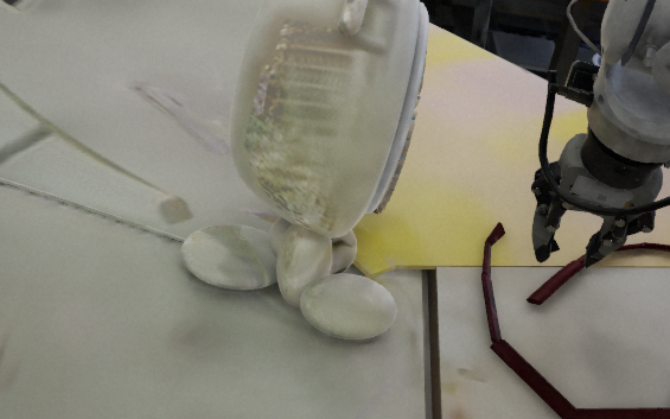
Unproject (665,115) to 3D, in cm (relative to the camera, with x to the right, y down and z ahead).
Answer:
(22.7, -6.4, 61.1)

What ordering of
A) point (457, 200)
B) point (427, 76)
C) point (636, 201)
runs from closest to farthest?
point (636, 201) → point (457, 200) → point (427, 76)

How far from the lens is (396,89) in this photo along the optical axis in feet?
2.074

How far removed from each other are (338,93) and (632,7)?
0.662ft

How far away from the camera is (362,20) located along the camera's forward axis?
24.72 inches

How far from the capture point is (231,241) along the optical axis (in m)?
0.766

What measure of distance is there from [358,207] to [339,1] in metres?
0.151

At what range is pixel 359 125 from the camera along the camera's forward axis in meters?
0.630

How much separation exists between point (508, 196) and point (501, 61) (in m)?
0.362

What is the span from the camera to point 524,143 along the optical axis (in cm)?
104.8

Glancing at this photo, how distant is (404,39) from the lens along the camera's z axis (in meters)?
0.639

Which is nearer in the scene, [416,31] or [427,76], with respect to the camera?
[416,31]

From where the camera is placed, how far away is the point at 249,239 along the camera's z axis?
2.536 feet

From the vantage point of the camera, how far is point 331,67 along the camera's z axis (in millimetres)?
631

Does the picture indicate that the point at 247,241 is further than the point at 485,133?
No

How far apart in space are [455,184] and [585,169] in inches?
10.92

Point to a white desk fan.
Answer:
(307,52)

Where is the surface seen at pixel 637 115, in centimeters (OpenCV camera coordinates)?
(20.6, -6.4, 60.7)
